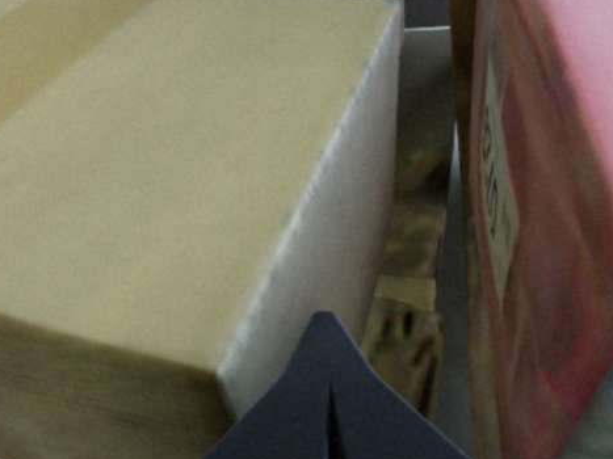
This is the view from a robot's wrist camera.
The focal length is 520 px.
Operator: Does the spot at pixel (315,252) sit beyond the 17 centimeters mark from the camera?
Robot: no
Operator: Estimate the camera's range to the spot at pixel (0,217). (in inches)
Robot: That's 3.9 inches.
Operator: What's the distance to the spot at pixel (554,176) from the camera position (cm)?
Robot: About 7.4 centimeters.
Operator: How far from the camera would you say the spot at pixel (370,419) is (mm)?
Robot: Depth: 67 millimeters.
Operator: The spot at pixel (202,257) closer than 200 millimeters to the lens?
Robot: yes
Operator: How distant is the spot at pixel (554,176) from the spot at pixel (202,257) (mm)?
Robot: I'd say 56 millimeters.
